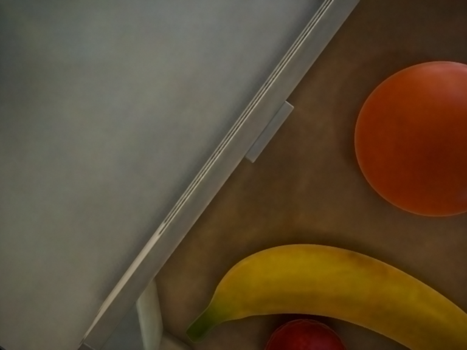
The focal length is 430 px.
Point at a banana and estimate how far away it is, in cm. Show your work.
Pixel: (425, 319)
Opposite edges: (214, 292), (448, 299)
Apparent size = √((448 - 214)² + (299 - 292)²) = 234 px
Real size ≈ 12.4 cm
Depth = focal length · real size / apparent size = 430 · 12.4 / 234 = 22.8 cm
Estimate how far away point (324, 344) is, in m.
0.23
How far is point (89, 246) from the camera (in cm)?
24.9
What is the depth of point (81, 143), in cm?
24.0
